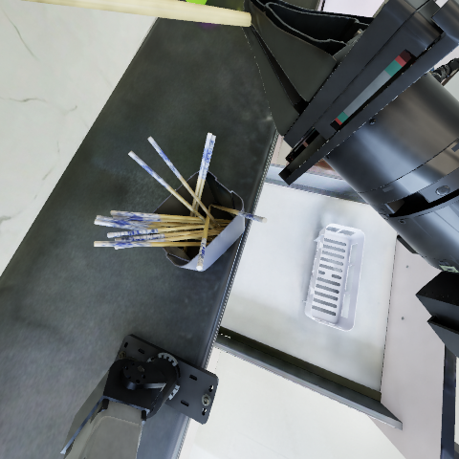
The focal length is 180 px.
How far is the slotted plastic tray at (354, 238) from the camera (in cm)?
48.4
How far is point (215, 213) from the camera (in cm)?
42.8
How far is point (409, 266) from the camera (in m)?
0.463
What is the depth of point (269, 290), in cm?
54.5
